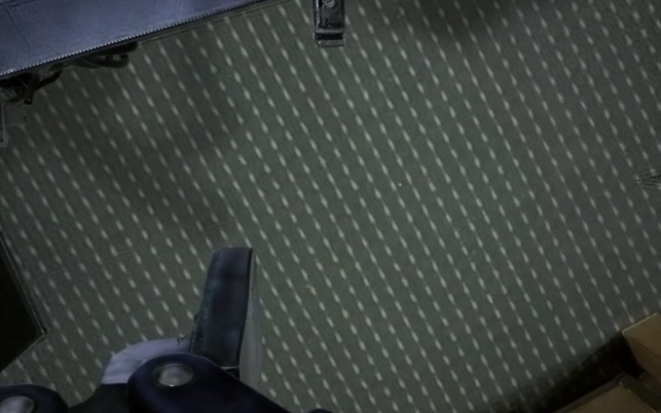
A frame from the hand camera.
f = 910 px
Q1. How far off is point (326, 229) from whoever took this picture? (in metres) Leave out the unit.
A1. 1.345

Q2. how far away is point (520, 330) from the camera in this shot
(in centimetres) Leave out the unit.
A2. 137.9

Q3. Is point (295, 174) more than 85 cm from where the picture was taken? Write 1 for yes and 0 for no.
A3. 1

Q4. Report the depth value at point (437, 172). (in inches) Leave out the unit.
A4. 53.0

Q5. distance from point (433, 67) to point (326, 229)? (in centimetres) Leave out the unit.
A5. 28.6

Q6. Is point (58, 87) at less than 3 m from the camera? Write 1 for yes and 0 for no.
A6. 1

